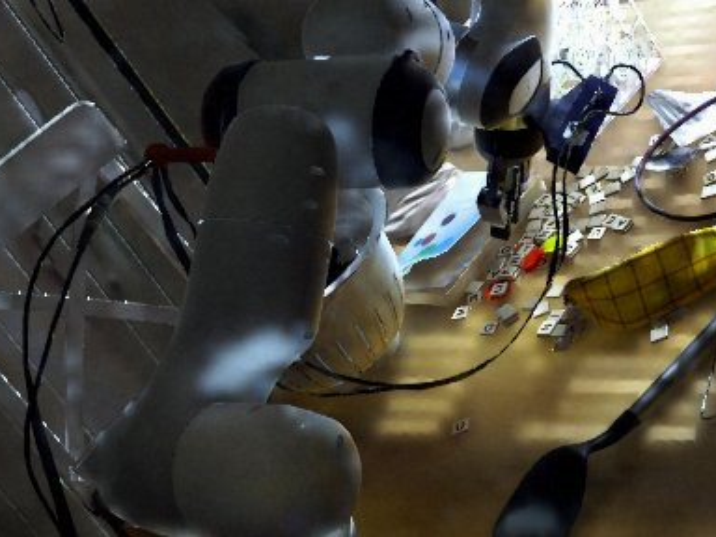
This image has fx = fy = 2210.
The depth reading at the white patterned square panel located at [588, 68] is 2.6m.
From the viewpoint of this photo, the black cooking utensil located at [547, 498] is 2.1m away.
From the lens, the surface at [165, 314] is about 3.2m away.
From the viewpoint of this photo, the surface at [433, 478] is 2.3m away.
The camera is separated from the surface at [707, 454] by 2.1m.
